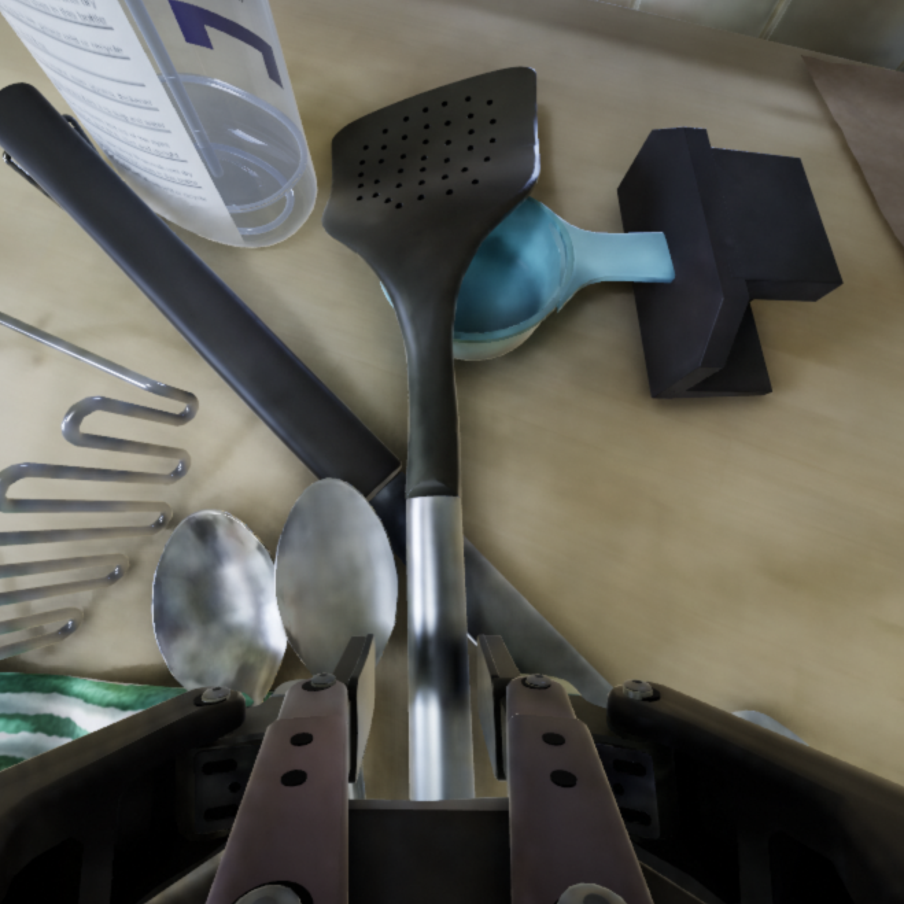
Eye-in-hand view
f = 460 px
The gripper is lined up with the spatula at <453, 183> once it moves 1 centimetre to the right and 17 centimetres up.
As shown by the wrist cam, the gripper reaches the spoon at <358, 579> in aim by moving up.
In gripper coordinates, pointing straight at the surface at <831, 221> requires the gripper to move up.
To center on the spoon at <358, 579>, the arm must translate left.
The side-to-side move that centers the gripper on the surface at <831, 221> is 19 centimetres to the right.
